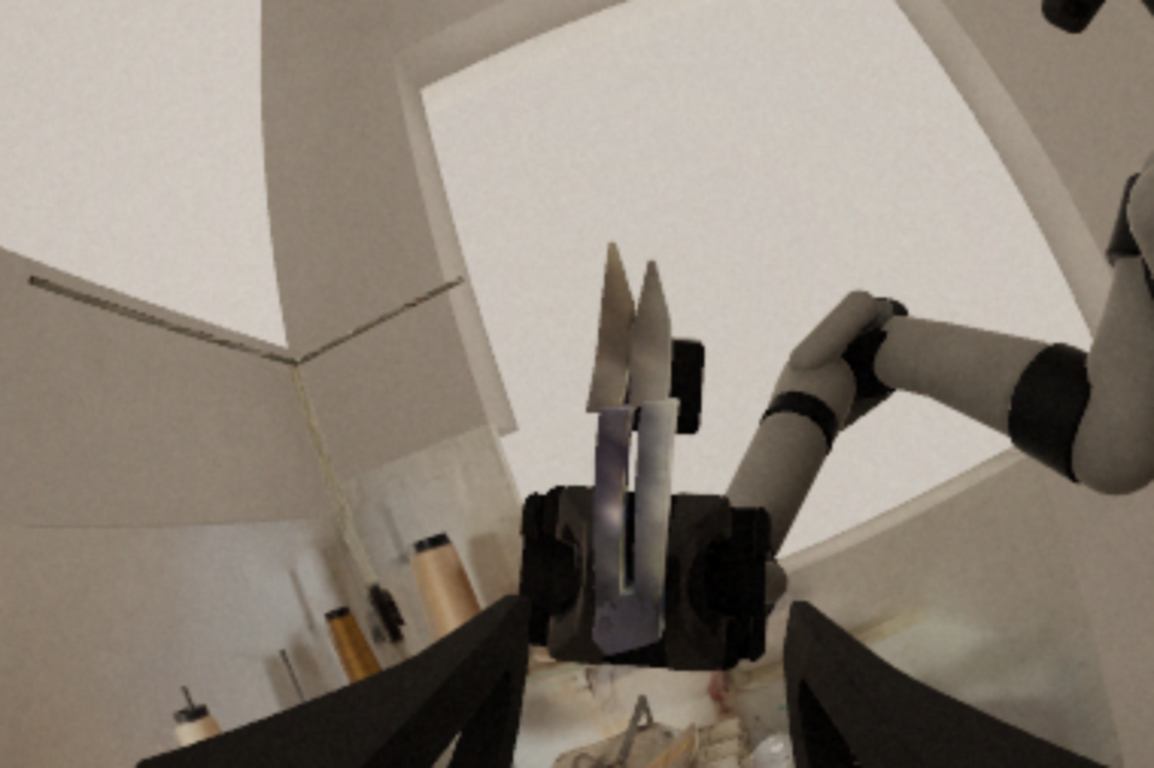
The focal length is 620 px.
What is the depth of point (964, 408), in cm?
44.6
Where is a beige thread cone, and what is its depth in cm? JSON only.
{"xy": [432, 581], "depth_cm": 61.8}
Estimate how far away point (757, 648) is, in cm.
22.3
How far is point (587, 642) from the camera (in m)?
0.178
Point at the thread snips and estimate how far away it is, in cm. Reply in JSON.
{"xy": [621, 614], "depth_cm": 14.8}
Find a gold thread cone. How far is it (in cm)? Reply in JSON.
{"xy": [359, 669], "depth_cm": 53.6}
